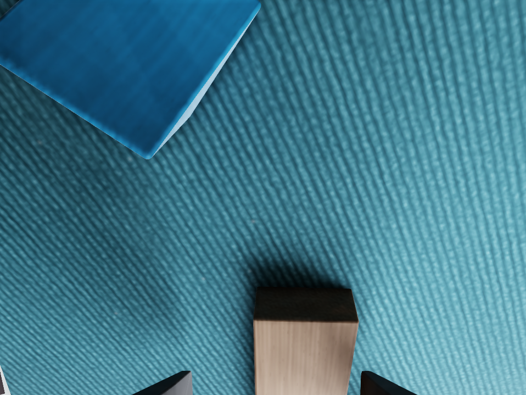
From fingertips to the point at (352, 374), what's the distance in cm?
2.8 cm
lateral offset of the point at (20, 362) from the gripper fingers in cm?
8.5 cm left
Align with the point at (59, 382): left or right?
left
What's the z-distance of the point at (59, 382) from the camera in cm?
12.5 cm
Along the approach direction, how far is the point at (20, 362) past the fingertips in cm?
1.2 cm
